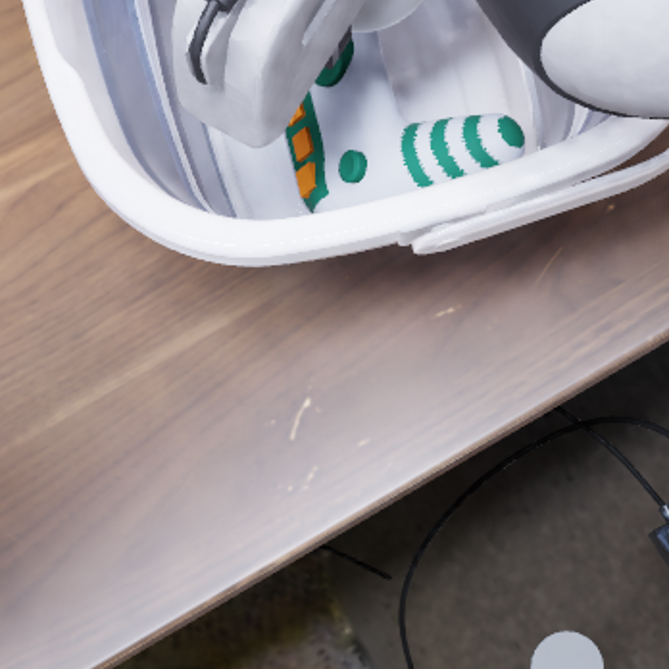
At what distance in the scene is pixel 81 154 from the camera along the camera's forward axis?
58.3 centimetres

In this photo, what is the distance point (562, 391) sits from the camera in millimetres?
762

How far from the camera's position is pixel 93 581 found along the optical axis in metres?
0.751

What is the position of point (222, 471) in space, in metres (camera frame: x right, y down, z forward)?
(-0.051, 0.063, 0.759)

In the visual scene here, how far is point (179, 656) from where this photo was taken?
1.598 metres

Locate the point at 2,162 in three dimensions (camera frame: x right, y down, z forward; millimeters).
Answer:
(-157, -81, 795)

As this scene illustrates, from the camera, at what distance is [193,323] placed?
77.5cm

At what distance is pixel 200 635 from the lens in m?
1.602

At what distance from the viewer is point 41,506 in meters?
0.759

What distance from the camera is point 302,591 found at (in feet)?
5.273

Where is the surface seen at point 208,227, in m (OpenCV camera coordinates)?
(-0.043, -0.037, 0.575)

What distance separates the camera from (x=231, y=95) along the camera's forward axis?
536 millimetres
